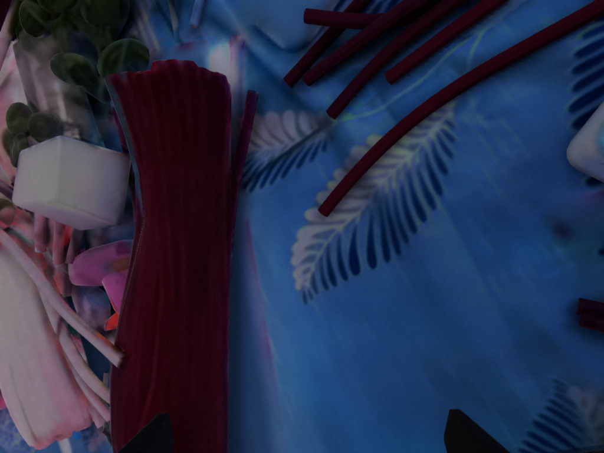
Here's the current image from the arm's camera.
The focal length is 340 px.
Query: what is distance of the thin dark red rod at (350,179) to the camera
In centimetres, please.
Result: Approximately 18.9 cm.
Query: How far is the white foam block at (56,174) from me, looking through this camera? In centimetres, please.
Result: Approximately 19.7 cm.
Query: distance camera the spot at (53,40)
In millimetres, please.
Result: Approximately 276 mm.
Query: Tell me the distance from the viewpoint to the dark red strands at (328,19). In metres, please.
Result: Approximately 0.185 m.
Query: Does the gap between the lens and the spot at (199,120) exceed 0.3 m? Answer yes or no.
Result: No.
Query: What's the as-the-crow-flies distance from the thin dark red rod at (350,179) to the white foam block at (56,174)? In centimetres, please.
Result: Approximately 17.0 cm.
